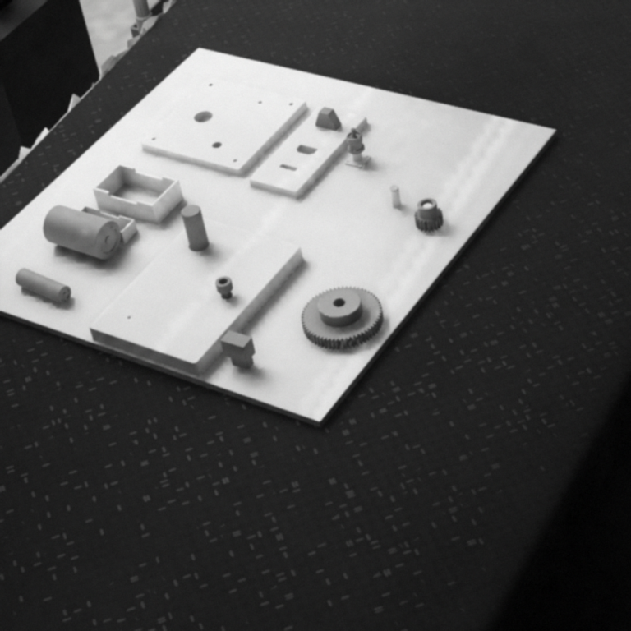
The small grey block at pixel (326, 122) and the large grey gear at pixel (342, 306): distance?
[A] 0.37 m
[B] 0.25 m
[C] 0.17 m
B
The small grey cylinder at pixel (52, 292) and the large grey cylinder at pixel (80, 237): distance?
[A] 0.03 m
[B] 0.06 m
B
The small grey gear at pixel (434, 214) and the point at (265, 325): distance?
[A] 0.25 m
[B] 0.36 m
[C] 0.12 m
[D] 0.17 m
D
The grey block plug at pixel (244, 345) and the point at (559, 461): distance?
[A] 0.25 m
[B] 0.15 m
A
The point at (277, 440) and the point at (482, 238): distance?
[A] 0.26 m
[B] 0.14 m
A
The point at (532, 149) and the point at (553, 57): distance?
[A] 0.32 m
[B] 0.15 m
B
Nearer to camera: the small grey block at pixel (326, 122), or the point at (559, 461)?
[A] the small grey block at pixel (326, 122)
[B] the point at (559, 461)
B
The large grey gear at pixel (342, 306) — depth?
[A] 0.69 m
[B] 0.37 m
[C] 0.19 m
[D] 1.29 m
D
